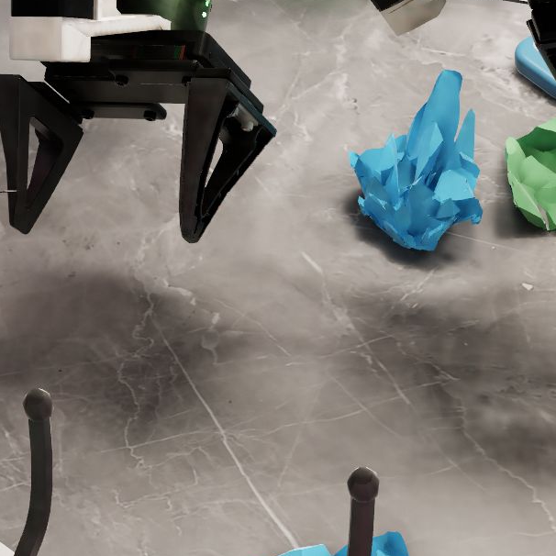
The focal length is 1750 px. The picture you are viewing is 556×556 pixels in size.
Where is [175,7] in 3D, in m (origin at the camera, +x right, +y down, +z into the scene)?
(-0.054, -0.141, 0.919)

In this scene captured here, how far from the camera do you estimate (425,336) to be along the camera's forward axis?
0.954 meters

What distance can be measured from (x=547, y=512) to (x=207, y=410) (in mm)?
189

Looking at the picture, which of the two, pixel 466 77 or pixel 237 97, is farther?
pixel 466 77

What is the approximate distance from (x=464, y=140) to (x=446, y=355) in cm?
13.4

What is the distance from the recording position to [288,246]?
101.0cm

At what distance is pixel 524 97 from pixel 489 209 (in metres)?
0.098

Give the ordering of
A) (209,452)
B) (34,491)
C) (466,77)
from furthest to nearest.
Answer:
(466,77) → (209,452) → (34,491)

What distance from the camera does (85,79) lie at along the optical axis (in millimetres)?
931

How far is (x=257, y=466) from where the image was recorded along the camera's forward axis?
35.69 inches

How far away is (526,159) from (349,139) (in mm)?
111

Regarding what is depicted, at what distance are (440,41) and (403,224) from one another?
0.182 m

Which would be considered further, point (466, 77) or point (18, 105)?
point (466, 77)

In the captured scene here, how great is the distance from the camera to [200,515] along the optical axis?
890 millimetres

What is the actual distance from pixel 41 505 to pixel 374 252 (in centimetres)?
62.3

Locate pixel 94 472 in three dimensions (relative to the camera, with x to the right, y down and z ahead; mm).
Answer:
(-96, 101, 915)

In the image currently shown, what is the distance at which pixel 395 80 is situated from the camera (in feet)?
3.598

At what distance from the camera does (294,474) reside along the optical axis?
900mm

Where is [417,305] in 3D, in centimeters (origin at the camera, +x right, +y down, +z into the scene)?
(7.7, 1.5, 96.9)

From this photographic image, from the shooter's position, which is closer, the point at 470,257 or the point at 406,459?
the point at 406,459

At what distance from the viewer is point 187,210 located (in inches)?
34.78

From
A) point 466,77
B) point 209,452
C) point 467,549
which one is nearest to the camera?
point 467,549

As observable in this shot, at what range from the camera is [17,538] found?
2.926 ft
